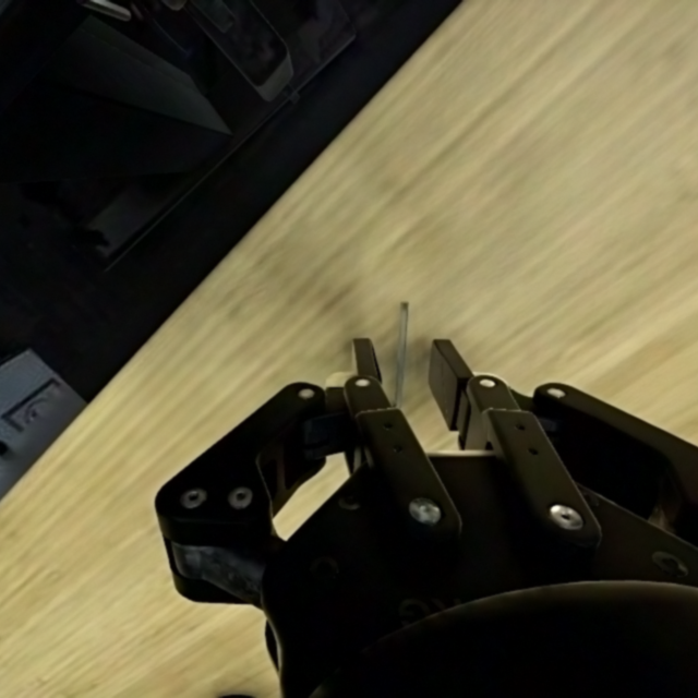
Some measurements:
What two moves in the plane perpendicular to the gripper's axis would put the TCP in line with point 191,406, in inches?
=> Go 3.9 in left and 1.2 in down.
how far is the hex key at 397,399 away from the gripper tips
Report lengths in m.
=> I'd put it at 0.025 m.
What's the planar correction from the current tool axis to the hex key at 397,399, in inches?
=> It's 0.1 in right and 1.0 in down.
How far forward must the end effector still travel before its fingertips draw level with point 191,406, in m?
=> Roughly 0.011 m ahead of the tips.
